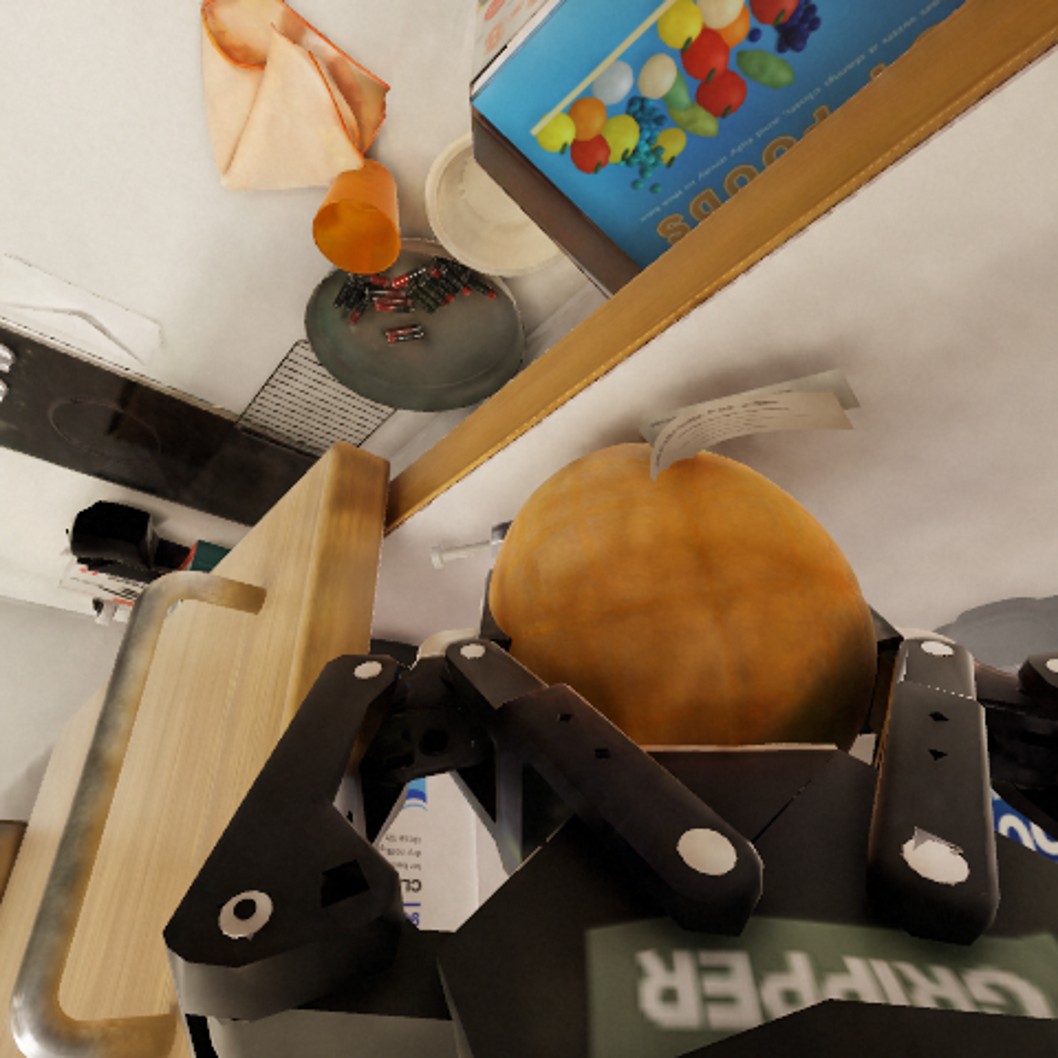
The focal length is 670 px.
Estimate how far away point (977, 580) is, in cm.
22.1
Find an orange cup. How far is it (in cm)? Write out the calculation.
Pixel: (358, 208)
Edge pixels: (315, 216), (398, 216)
Span in pixels = 398 - 315 = 83 px
True span ~ 8.0 cm
Distance from the camera = focal length * true span / span in pixels = 670 * 8.0 / 83 = 64.6 cm
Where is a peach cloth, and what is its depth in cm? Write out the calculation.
Pixel: (322, 120)
Edge pixels: (202, 95), (385, 95)
Span in pixels = 385 - 202 = 183 px
True span ~ 15.6 cm
Distance from the camera = focal length * true span / span in pixels = 670 * 15.6 / 183 = 57.1 cm
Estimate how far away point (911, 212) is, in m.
0.106
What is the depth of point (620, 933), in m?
0.072
